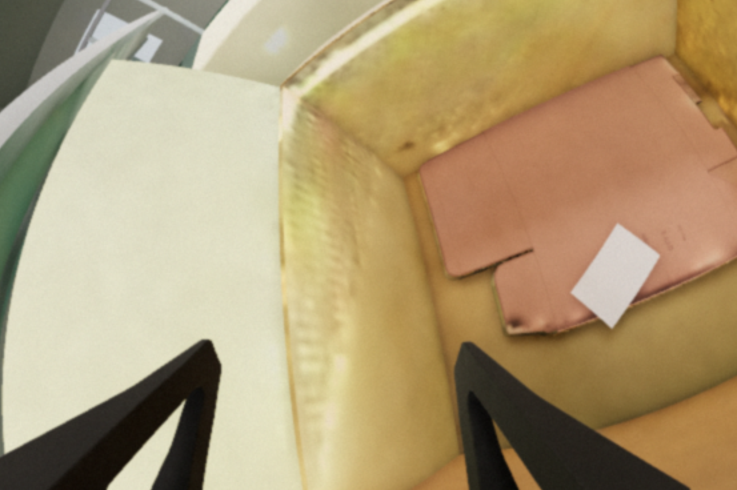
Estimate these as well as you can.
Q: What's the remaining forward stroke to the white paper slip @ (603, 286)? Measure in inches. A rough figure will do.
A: 5
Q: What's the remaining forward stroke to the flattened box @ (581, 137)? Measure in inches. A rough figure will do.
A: 9
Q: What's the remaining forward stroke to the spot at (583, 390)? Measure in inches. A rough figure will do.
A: 3
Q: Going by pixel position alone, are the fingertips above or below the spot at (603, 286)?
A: below
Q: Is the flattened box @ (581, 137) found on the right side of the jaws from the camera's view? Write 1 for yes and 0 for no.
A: 1
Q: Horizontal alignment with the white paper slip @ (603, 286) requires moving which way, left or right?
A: right
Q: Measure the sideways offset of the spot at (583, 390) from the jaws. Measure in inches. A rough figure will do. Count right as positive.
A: 9
